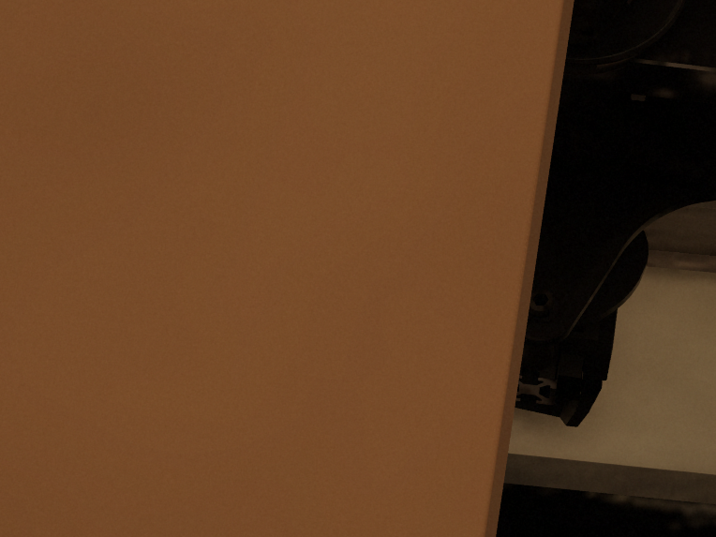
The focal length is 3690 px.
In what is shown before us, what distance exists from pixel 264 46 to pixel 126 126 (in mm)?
13

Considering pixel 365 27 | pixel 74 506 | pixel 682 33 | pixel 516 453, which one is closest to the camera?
pixel 74 506

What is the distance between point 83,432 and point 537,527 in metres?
0.476

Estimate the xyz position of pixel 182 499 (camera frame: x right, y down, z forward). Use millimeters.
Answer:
(-13, 17, 279)

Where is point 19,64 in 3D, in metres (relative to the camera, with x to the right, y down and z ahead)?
(-0.028, -0.017, 0.300)

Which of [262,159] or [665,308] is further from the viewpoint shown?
[665,308]

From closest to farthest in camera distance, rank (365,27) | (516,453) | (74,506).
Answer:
(74,506)
(365,27)
(516,453)

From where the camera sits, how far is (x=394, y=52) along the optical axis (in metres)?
0.299

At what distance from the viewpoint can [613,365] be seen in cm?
77.6

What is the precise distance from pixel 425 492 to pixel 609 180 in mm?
428

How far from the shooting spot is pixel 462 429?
0.921ft

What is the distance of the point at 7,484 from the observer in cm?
28.1

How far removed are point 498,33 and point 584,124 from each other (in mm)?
390

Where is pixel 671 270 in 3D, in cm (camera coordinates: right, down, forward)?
(6.7, 0.0, 78.7)

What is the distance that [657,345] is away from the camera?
0.778 metres

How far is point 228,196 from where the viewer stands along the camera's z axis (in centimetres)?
29.3

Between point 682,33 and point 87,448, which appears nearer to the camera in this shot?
point 87,448

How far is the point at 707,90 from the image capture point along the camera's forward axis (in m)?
0.670

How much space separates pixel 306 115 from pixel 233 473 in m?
0.033

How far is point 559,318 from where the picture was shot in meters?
0.687

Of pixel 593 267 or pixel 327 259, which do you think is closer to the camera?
pixel 327 259

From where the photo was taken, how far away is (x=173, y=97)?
29.8 centimetres

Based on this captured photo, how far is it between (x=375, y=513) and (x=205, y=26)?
4.7 cm
